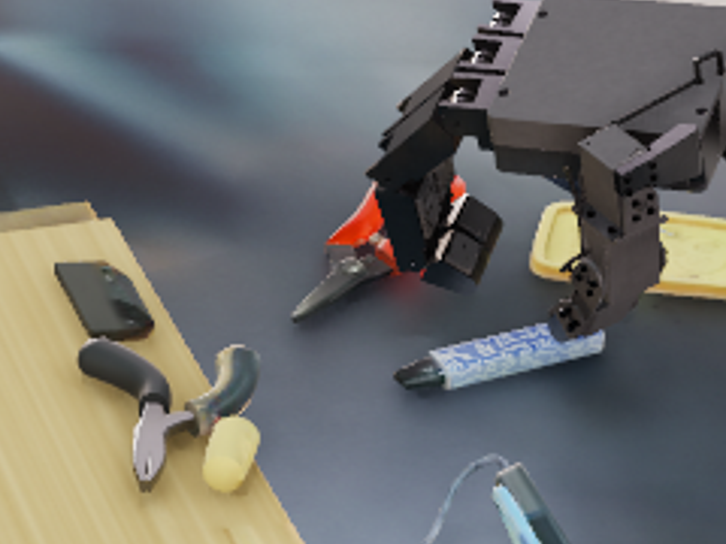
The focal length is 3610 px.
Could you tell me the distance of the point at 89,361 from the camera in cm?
165.4

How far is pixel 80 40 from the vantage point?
207.1 centimetres

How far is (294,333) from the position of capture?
177.0cm

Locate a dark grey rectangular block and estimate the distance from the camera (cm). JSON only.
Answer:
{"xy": [110, 297], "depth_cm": 172.0}

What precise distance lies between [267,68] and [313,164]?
4.94 inches

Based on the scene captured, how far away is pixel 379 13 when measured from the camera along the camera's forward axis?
211.4cm

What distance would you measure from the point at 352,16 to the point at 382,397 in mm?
445

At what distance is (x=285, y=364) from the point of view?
174.3cm

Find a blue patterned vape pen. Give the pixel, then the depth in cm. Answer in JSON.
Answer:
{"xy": [452, 370], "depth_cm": 171.7}

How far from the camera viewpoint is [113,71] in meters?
2.04

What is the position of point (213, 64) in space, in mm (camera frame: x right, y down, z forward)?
(-85, -117, 2046)

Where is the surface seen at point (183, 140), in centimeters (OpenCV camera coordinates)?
(-9.8, -7.1, 195.9)

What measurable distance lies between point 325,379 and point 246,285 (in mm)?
102

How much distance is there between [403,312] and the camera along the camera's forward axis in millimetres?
1791

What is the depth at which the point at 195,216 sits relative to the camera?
188.0cm

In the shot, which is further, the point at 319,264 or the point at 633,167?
the point at 319,264

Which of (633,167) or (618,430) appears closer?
(633,167)

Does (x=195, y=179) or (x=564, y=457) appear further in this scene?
(x=195, y=179)

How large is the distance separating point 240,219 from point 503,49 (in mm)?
246
